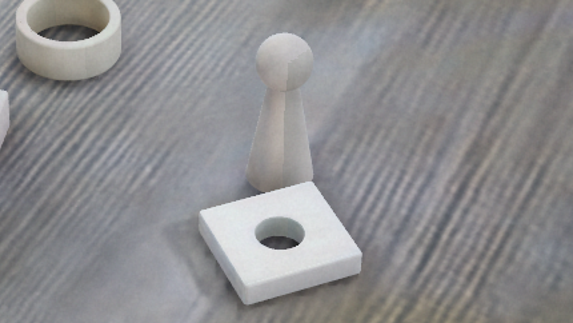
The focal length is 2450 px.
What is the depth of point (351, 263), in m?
0.84
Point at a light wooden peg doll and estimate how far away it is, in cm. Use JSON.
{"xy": [287, 122], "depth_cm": 86.4}
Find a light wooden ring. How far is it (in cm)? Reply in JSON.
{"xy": [83, 67], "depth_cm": 92.6}
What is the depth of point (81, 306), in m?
0.84
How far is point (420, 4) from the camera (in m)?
0.97
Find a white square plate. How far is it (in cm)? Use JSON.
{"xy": [332, 255], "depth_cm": 84.2}
